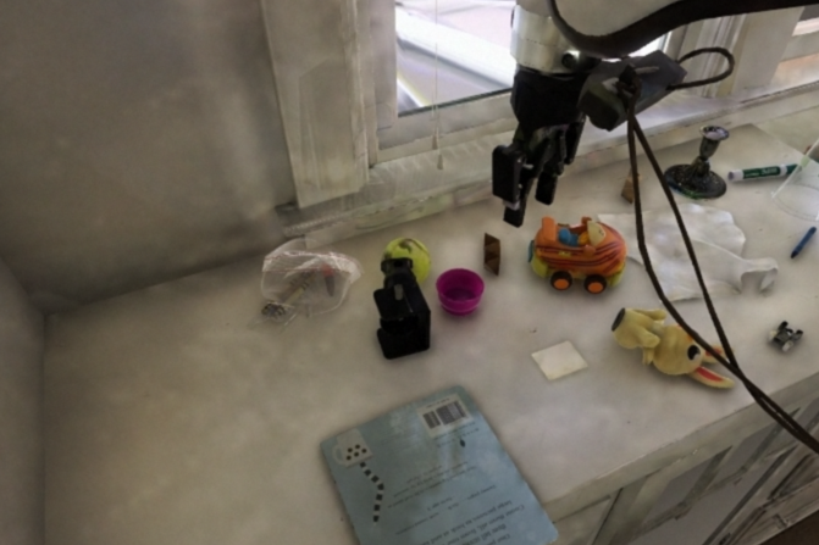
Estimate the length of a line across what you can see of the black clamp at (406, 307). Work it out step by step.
Actual size ≈ 5.4 cm
Opposite edges: (378, 310), (428, 305)
Size in the image = sqrt((428 - 378)^2 + (310 - 305)^2) = 50 px
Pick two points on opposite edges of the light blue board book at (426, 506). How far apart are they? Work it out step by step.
Actual size ≈ 15.9 cm
Opposite edges: (356, 537), (516, 469)
Size in the image = sqrt((516 - 356)^2 + (537 - 469)^2) = 174 px
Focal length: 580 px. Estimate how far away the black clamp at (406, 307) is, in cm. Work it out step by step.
Distance from the camera = focal length * actual size / size in the image = 580 * 5.4 / 50 = 62.6 cm
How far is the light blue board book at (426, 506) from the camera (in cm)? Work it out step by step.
Distance from the camera = focal length * actual size / size in the image = 580 * 15.9 / 174 = 53.0 cm
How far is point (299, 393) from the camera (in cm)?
62.5
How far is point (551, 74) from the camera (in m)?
0.53
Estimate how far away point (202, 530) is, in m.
0.52
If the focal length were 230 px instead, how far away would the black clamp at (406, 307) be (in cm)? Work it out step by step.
Distance from the camera = focal length * actual size / size in the image = 230 * 5.4 / 50 = 24.8 cm
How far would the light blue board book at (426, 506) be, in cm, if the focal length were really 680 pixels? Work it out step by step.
Distance from the camera = focal length * actual size / size in the image = 680 * 15.9 / 174 = 62.1 cm
